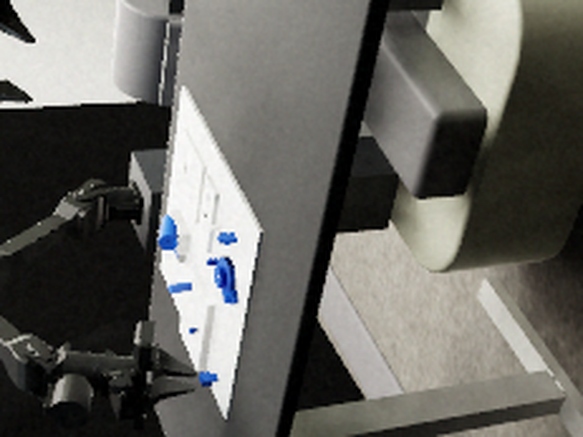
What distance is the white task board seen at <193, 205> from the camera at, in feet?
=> 6.4 ft.
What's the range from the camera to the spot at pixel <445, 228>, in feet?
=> 7.4 ft.
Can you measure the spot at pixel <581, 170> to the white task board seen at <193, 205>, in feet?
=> 2.5 ft.
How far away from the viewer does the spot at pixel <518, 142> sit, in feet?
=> 6.9 ft.
